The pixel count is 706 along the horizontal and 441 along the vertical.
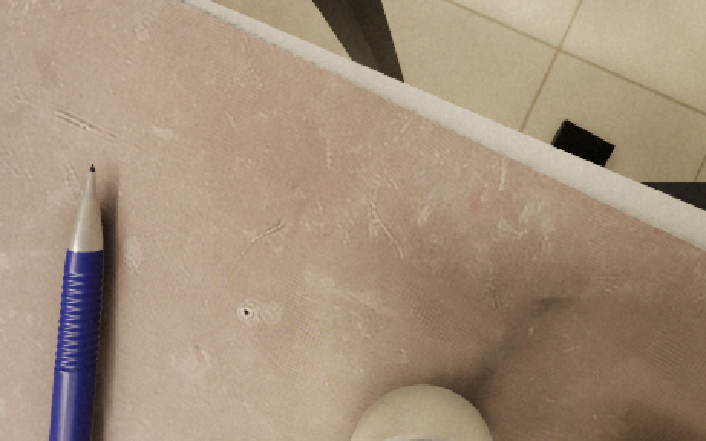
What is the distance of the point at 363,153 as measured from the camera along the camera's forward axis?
10.8 cm

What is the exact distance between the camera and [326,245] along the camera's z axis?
0.113 meters

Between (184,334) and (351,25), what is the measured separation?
0.403m

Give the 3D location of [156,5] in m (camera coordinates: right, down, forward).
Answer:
(-0.050, -0.060, 0.117)

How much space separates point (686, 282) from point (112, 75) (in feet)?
0.567

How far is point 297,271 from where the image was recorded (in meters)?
0.116

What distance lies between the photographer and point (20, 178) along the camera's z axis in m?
0.131

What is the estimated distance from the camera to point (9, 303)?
0.136 meters

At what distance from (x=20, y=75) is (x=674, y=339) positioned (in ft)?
0.657

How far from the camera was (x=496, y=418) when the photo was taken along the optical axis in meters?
0.107

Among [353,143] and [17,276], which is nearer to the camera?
[353,143]

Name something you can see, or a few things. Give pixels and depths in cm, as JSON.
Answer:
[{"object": "blue pen", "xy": [69, 434], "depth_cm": 12.6}]

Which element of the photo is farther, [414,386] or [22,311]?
[22,311]

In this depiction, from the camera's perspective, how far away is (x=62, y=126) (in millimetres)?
126

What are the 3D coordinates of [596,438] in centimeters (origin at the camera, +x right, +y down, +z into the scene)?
(7.3, 6.5, 10.0)

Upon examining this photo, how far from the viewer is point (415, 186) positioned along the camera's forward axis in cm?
10.5

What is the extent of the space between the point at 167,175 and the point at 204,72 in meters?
0.031
